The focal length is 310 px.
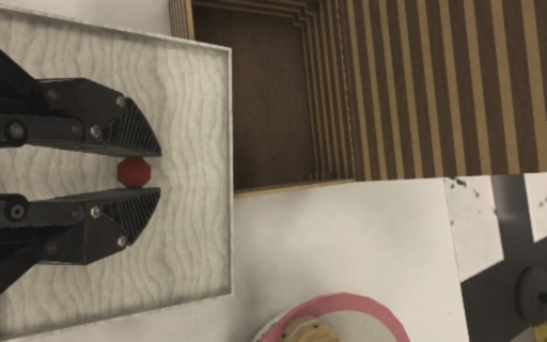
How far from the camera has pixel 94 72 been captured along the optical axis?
0.643ft

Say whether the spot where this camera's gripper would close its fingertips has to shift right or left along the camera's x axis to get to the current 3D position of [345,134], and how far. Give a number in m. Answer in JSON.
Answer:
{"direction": "right", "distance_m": 0.152}

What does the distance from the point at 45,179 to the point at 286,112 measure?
24.0 cm

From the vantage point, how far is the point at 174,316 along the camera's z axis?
0.301m

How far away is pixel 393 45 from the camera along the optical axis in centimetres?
26.8

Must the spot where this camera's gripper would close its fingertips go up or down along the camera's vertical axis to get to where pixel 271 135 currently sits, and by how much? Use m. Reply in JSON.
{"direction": "up", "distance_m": 0.041}

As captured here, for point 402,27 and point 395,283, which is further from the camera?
point 395,283

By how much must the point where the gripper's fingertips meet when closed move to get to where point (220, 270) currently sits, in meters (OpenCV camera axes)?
(0.041, 0.073, 0.046)

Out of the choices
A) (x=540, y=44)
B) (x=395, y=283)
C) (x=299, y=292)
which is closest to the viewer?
(x=540, y=44)

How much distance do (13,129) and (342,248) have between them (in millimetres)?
357

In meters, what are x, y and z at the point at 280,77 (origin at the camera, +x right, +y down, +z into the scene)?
(0.008, -0.106, 0.357)

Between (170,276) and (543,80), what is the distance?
0.272 metres

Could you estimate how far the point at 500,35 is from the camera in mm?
211

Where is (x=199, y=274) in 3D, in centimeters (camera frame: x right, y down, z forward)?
(-5.3, 7.4, 22.6)

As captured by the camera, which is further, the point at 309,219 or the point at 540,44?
the point at 309,219

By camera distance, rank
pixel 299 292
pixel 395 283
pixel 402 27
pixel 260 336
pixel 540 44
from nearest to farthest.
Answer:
1. pixel 540 44
2. pixel 402 27
3. pixel 260 336
4. pixel 299 292
5. pixel 395 283

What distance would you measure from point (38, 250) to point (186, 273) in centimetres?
13.1

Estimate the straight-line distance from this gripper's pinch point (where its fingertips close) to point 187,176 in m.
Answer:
0.040

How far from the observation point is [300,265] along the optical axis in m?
0.363

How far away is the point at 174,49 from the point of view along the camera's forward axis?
22.0 cm

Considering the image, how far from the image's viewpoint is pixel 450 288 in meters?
0.471

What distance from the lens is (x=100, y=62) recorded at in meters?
0.198

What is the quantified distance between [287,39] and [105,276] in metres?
0.300

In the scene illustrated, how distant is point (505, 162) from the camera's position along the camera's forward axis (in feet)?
0.702

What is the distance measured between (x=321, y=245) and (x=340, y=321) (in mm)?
94

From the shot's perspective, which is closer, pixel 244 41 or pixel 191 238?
pixel 191 238

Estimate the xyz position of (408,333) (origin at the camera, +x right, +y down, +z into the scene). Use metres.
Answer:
(0.185, 0.223, 0.430)
